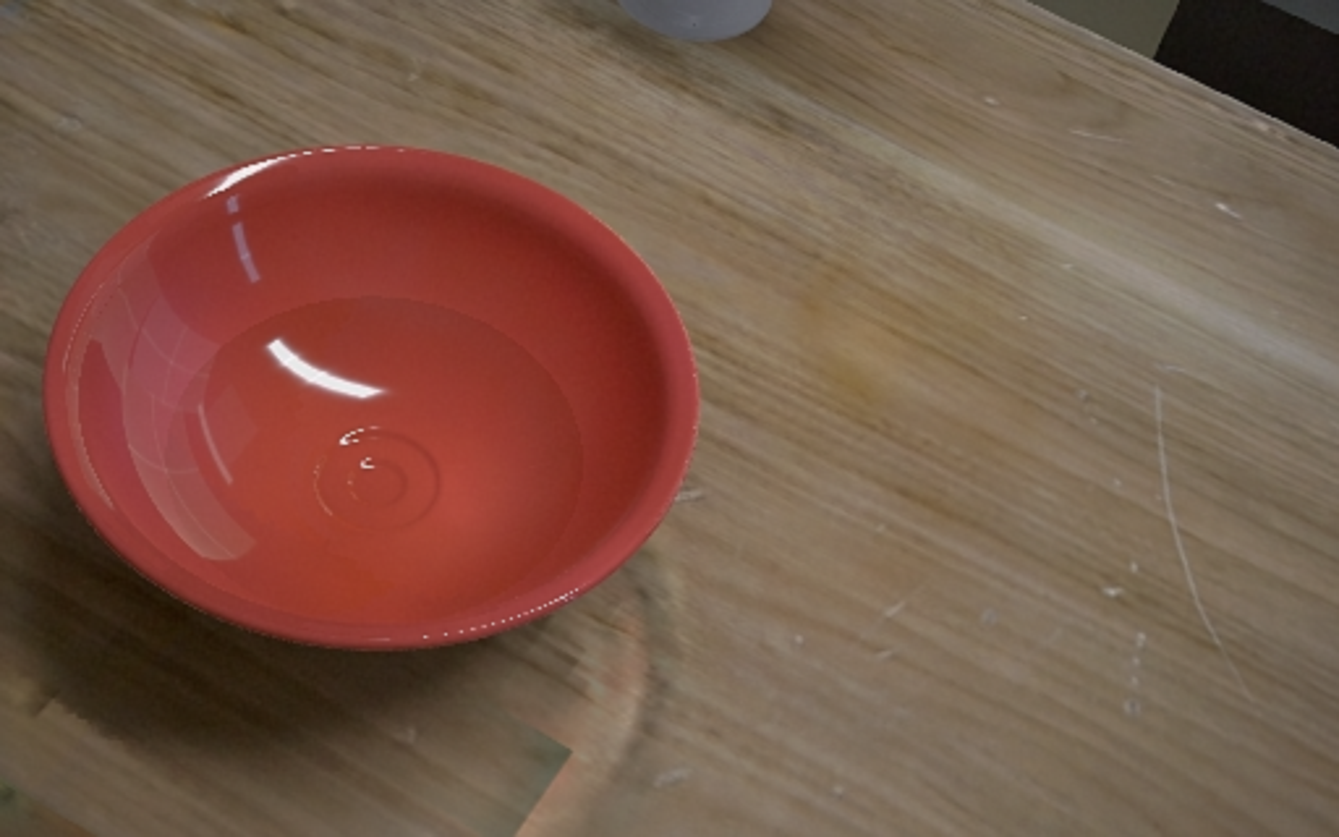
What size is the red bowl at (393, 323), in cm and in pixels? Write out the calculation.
Actual span ≈ 16.3 cm
Edge pixels: (41, 397), (700, 397)
Span in pixels = 700 − 41 = 659 px
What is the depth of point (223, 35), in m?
0.60
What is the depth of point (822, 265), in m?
0.57
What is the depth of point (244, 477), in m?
0.48
